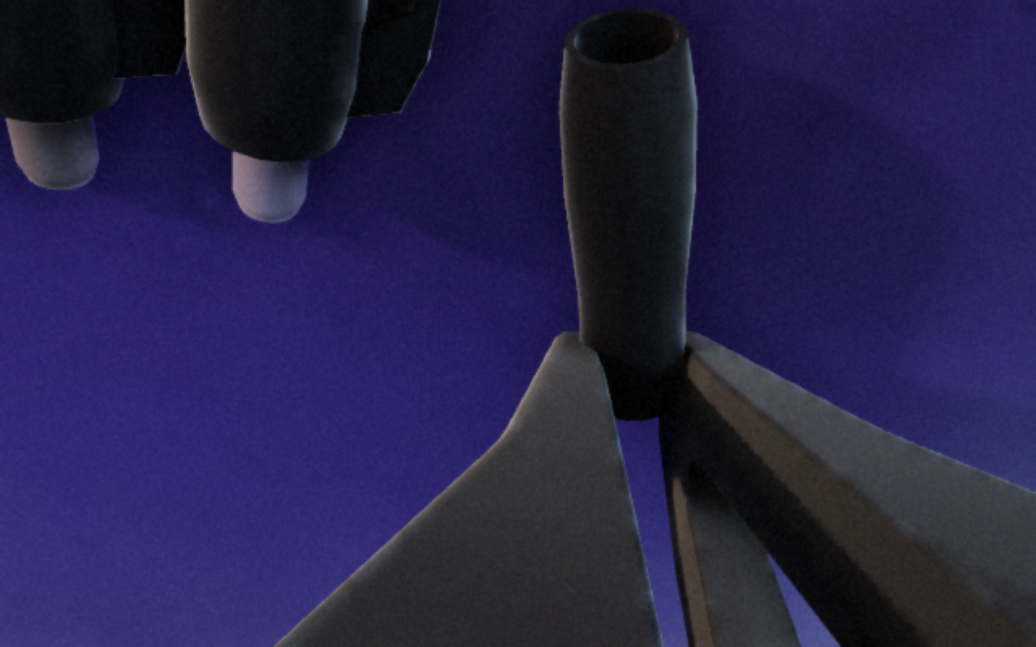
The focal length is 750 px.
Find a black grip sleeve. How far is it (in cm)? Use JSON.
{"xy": [633, 94], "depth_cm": 5.1}
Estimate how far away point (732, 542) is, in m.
0.07
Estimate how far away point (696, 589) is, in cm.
7.1
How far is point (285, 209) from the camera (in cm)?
6.4
